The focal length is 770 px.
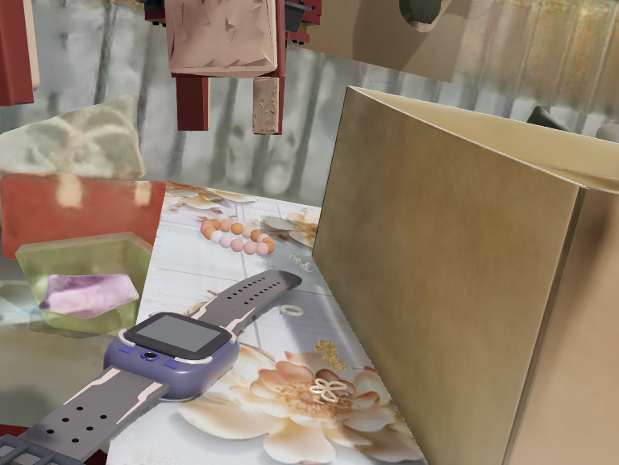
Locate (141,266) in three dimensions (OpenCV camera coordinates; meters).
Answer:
(-0.318, 0.065, 1.472)

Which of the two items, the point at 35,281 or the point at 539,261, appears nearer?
the point at 539,261

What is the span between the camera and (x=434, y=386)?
0.949 feet

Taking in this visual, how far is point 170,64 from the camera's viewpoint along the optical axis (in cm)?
15.6

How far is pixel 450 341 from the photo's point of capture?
0.917 feet

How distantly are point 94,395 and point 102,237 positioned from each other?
4.124 feet

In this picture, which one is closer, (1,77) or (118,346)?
(1,77)

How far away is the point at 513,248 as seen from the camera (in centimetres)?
24.1

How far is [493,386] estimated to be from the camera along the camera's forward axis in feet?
0.799

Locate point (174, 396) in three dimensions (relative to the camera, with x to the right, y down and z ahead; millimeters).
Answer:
(-50, 61, 290)

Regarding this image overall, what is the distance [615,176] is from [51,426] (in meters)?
0.444

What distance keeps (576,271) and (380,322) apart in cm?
15.6

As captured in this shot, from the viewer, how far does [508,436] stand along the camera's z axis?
23.0cm

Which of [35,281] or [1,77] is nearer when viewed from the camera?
[1,77]

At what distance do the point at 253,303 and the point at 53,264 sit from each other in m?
1.161

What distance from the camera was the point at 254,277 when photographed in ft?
1.393

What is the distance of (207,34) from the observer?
0.499ft

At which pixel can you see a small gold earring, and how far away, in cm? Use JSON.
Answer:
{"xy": [325, 345], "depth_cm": 37.2}

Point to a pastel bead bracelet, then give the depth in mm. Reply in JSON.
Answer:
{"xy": [267, 245], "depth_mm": 513}
